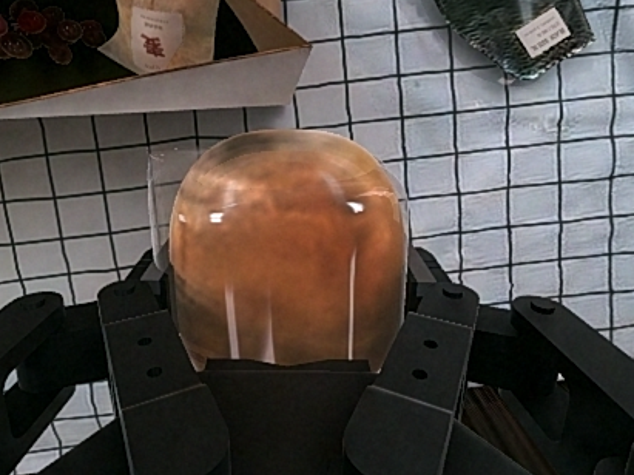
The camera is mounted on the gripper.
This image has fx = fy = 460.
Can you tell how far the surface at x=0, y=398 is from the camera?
8.5 centimetres
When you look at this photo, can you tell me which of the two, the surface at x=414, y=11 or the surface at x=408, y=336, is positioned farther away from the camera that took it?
the surface at x=414, y=11
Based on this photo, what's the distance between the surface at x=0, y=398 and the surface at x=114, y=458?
3.5 centimetres
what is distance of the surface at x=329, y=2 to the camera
38.1 centimetres
